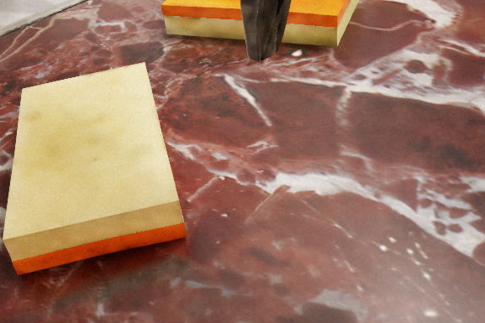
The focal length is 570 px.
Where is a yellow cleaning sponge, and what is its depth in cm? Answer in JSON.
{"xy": [103, 158], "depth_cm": 25.2}
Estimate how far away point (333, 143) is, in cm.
26.8
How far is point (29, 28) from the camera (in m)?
0.437
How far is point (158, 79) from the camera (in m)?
0.342
